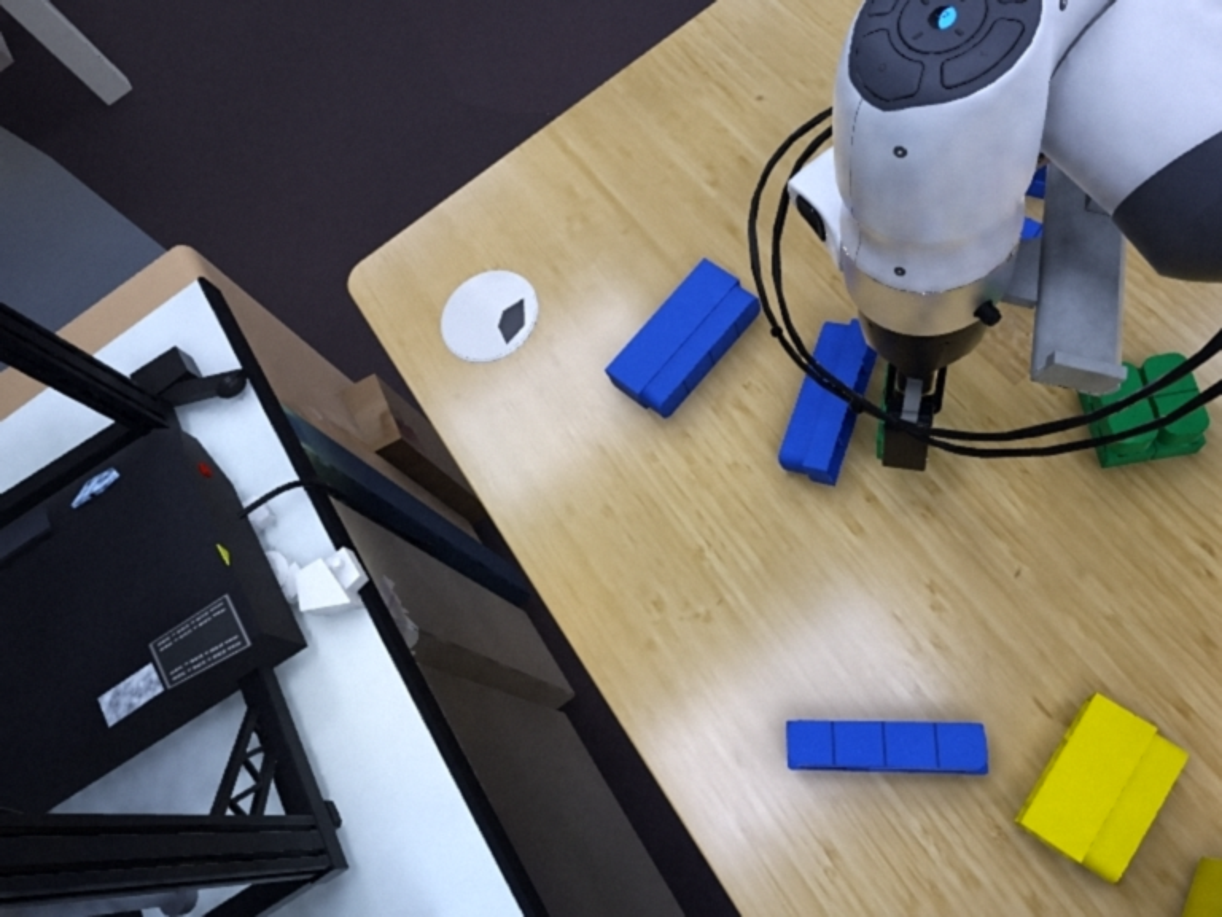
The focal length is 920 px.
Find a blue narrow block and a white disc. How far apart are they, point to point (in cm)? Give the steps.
Blue narrow block: pixel (930, 755), depth: about 58.0 cm
White disc: pixel (473, 314), depth: about 83.9 cm
Difference in the image plane: about 45.5 cm
Depth difference = 83.9 - 58.0 = 25.9 cm
Total distance = sqrt(difference in the image plane^2 + depth difference^2) = sqrt(45.5^2 + 25.9^2) = 52.4 cm
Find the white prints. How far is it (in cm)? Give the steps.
Position in the image: (328, 578)
Edge pixels: (317, 560), (319, 615)
Span in pixels = sqrt((319 - 317)^2 + (615 - 560)^2) = 55 px
True span: about 4.3 cm
Depth = focal length * true span / span in pixels = 920 * 4.3 / 55 = 71.9 cm
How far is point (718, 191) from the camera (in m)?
0.820
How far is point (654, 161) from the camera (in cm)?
85.0
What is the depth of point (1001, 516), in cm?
65.9
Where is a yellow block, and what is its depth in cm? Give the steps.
Position in the image: (1106, 749)
Edge pixels: (1063, 856), (1143, 719)
Span in pixels = sqrt((1143 - 1063)^2 + (856 - 719)^2) = 159 px
True span: about 9.7 cm
Depth = focal length * true span / span in pixels = 920 * 9.7 / 159 = 56.1 cm
